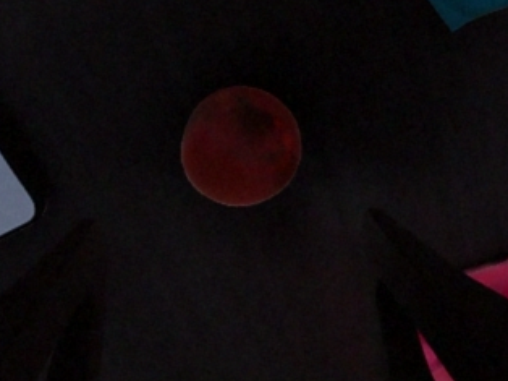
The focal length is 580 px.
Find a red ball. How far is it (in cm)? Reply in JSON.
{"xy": [232, 132], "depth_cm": 14.4}
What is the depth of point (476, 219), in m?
0.187
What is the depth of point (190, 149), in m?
0.150
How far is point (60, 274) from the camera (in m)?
0.087
